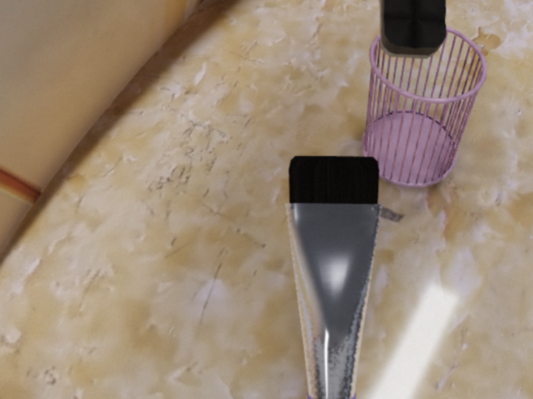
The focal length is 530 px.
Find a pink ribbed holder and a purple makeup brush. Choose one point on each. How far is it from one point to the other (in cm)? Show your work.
Pink ribbed holder: at (392, 137), depth ≈ 41.5 cm
Purple makeup brush: at (322, 201), depth ≈ 11.6 cm
Offset across the image ≈ 9.5 cm
Depth offset = 41.5 − 11.6 = 29.9 cm
Total distance = √(offset across the image² + depth offset²) = √(9.5² + 29.9²) = 31.4 cm
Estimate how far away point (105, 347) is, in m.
0.34
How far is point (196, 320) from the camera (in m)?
0.35
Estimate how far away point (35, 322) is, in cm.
34.4
